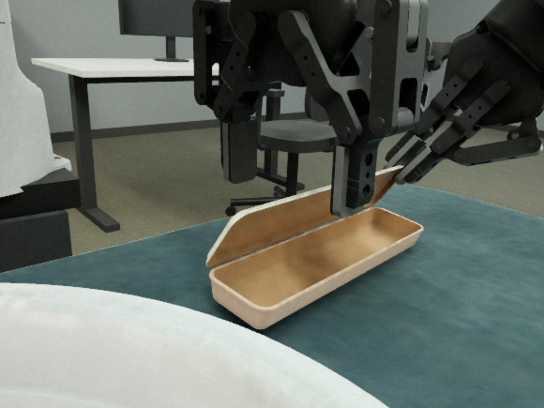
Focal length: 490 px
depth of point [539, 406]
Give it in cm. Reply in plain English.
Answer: Roughly 23.5 centimetres.
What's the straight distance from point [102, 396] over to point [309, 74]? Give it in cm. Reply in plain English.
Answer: About 16.2 centimetres apart.
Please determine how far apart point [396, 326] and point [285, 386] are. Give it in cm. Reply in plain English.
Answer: ~20.5 centimetres
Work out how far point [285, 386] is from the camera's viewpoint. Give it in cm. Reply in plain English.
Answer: Roughly 10.7 centimetres.
